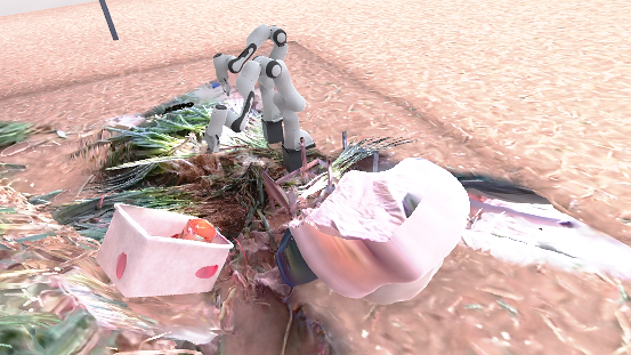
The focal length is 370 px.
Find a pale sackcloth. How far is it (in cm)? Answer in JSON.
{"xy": [367, 250], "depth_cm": 159.4}
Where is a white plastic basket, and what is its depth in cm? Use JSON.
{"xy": [135, 230], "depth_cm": 161.1}
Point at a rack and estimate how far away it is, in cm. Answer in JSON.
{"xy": [277, 190], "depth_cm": 219.3}
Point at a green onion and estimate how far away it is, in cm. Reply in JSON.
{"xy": [148, 167], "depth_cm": 288.2}
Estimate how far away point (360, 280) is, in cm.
161.2
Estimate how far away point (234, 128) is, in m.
2.175
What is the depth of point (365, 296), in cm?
174.3
